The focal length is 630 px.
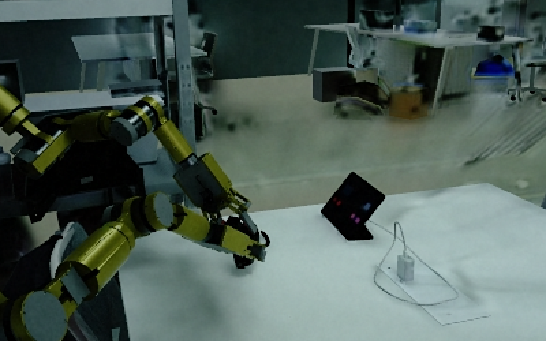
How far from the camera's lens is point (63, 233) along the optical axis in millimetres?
1342

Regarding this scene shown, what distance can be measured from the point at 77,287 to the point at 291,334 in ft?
1.563

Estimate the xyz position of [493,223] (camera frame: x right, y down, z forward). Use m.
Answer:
(0.598, 0.143, 1.721)

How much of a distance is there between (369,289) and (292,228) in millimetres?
398

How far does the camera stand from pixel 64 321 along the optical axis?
816mm

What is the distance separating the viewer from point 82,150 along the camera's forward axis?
2120 mm

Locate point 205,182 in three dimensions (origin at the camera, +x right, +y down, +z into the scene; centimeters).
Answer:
(-14.8, 2.6, 139.2)

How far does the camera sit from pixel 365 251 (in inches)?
61.31

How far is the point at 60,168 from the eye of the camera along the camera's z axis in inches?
83.11

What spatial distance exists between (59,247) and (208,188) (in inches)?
13.09

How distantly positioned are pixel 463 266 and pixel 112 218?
0.831m

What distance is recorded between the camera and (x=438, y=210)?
5.979 feet

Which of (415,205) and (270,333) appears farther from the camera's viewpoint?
(415,205)

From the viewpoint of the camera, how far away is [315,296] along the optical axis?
1.339m

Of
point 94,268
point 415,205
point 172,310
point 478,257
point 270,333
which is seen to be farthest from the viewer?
point 415,205

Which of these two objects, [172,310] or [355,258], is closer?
[172,310]

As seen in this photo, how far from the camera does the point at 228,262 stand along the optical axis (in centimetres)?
151.4
